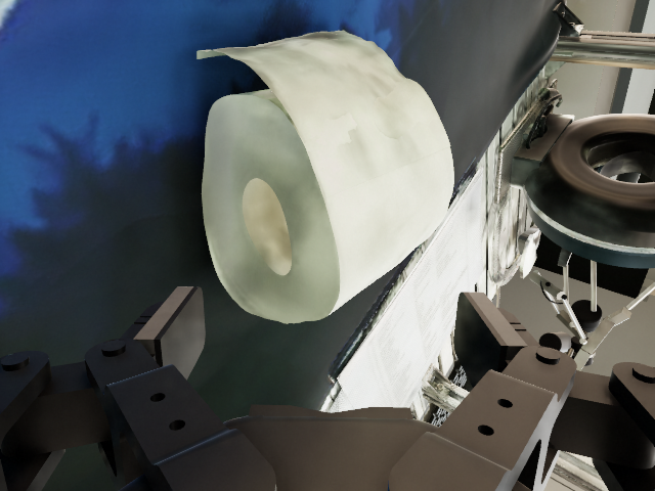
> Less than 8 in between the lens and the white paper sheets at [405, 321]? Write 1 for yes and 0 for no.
0
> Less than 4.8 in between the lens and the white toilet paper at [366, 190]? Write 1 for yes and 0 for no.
0
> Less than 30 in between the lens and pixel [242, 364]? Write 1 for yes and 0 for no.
1
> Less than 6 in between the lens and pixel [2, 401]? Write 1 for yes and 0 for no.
1
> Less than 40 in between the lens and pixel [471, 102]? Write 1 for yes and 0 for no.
1
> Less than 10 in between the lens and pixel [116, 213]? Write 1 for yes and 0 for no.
1
